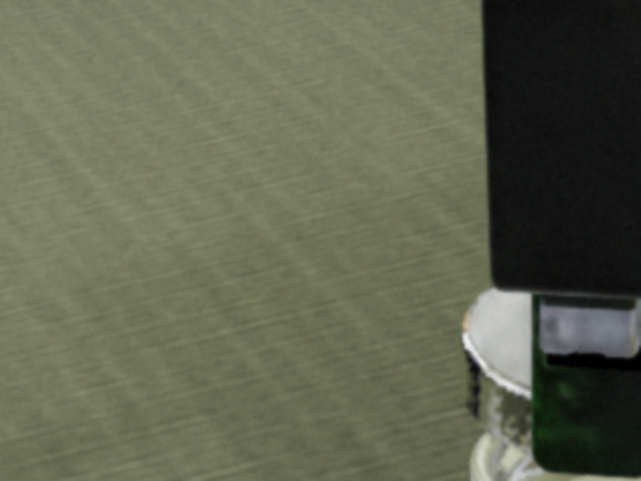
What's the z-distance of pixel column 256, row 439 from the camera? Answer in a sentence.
As far as I can tell, pixel column 256, row 439 is 2.2 meters from the camera.
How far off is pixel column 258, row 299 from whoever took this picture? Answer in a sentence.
In this image, the depth of pixel column 258, row 299 is roughly 2.4 meters.
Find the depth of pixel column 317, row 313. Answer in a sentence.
Pixel column 317, row 313 sits 2.4 meters from the camera.
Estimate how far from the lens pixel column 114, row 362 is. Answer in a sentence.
Pixel column 114, row 362 appears at a camera distance of 2.3 meters.
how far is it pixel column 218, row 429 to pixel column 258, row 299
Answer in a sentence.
Measured in 3D, the distance from pixel column 218, row 429 to pixel column 258, row 299 is 0.2 meters.
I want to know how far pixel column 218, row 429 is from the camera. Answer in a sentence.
Seen from the camera, pixel column 218, row 429 lies at a depth of 2.2 meters.
